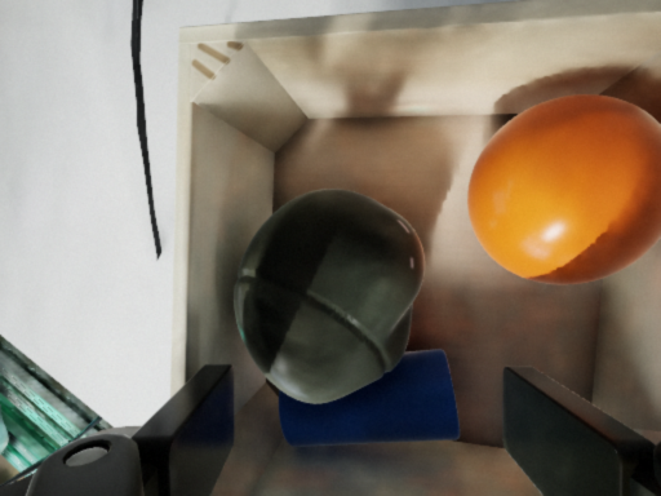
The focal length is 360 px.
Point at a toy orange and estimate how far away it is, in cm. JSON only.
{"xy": [598, 156], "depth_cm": 7.9}
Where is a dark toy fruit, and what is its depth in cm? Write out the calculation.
Location: (329, 309)
Endpoints: (300, 400), (351, 191)
Apparent size = √((351 - 300)² + (400 - 191)²) = 215 px
Actual size ≈ 6.4 cm
Distance = focal length · actual size / apparent size = 360 · 6.4 / 215 = 10.7 cm
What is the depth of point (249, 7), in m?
0.293
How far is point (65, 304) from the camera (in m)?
0.347
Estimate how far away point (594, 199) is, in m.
0.079
